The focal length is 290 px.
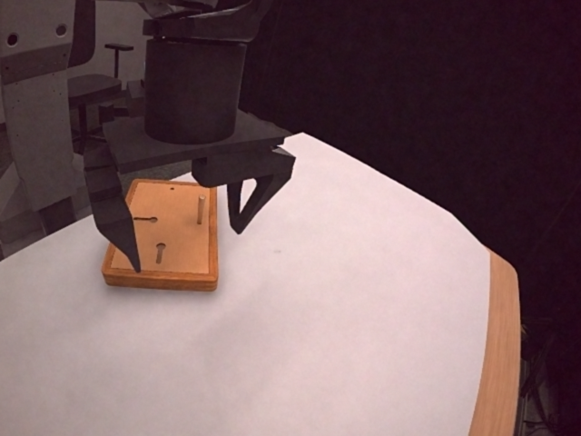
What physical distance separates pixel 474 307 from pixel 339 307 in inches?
8.80

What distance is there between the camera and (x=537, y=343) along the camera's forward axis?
105.1cm

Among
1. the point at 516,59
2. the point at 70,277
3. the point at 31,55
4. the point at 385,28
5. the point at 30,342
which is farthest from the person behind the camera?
the point at 385,28

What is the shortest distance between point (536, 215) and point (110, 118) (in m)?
1.734

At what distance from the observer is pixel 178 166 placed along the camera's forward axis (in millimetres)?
1768

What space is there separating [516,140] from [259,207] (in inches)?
60.65

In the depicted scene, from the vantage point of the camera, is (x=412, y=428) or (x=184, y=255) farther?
(x=184, y=255)

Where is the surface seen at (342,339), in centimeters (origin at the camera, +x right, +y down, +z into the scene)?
(5.4, 12.5, 28.3)

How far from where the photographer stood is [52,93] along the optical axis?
526 millimetres

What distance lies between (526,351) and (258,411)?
165.6 cm

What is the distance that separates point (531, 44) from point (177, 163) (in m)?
2.143

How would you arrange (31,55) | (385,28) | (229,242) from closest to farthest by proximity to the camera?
(229,242)
(31,55)
(385,28)

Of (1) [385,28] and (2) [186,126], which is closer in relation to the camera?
(2) [186,126]

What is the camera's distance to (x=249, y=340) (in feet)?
0.848

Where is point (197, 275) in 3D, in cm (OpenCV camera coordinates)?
(-9.2, 5.7, 27.6)

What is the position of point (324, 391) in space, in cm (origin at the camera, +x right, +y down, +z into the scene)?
(3.1, 15.6, 23.3)

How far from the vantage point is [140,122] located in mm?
164

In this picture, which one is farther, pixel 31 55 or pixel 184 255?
pixel 31 55

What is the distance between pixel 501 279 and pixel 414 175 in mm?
1210

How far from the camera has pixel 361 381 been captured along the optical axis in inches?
9.72

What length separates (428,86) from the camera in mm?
1358

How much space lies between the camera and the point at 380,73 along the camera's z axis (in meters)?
1.509

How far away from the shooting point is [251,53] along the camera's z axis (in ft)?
4.647
